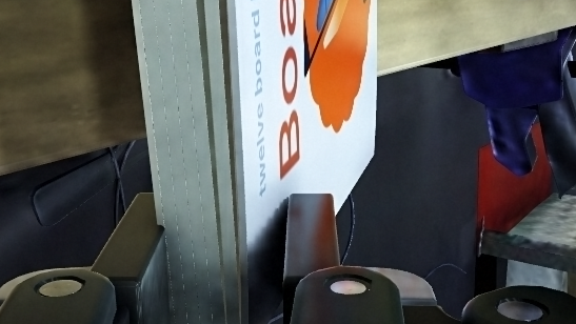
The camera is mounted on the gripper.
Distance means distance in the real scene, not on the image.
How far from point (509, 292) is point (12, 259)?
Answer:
Around 102.4 cm.
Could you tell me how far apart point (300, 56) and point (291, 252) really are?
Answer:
Around 4.1 cm.
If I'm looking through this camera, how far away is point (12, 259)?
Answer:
Around 103.5 cm.
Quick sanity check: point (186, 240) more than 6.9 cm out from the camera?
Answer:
Yes.
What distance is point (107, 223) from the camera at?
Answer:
Around 115.5 cm.
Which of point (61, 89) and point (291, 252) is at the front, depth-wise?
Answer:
Point (291, 252).
